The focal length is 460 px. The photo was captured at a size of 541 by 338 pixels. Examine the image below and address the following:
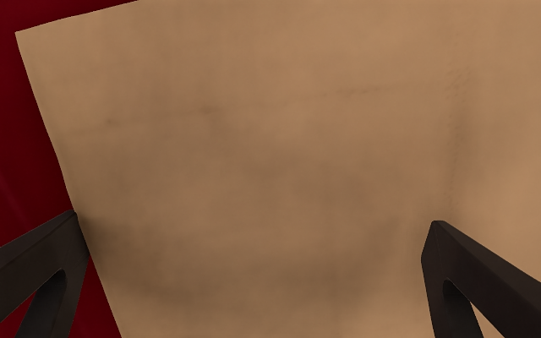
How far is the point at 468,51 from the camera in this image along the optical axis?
0.357ft

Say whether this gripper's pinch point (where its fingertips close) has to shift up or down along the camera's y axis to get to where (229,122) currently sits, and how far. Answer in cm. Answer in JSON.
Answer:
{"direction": "up", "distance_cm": 2.7}

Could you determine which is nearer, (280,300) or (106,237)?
(106,237)

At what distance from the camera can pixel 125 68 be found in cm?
9.4

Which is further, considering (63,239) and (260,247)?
(260,247)

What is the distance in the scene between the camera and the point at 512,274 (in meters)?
0.086

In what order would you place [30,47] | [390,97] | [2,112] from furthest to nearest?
[2,112] → [390,97] → [30,47]

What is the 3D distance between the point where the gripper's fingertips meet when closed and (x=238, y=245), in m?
0.009

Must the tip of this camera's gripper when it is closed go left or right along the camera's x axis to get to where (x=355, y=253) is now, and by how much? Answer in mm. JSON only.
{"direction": "right", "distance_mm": 28}

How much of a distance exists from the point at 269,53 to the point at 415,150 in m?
0.048

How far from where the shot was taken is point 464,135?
12.1cm

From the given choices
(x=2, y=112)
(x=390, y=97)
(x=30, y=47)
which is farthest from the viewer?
(x=2, y=112)

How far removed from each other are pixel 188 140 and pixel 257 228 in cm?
3.2

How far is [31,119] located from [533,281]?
5.22 inches

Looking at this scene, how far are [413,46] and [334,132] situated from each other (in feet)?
0.087

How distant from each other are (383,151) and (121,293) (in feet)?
0.262

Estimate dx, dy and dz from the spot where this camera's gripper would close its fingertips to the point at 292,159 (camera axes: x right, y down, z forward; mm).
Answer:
(9, -19, -5)

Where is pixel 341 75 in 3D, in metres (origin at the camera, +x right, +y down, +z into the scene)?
(0.016, -0.021, 0.105)

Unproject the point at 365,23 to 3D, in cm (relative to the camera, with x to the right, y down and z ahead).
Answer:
(2.1, -3.1, 10.0)

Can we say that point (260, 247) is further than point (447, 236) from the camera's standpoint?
Yes

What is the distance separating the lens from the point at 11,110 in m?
0.132

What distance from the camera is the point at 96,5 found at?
0.123m

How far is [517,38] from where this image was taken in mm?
111

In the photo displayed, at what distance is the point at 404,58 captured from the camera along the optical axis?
106 mm

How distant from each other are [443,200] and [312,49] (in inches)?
2.42

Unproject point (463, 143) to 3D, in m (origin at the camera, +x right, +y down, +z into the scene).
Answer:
(0.051, -0.007, 0.123)

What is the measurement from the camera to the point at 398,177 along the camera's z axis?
124 mm
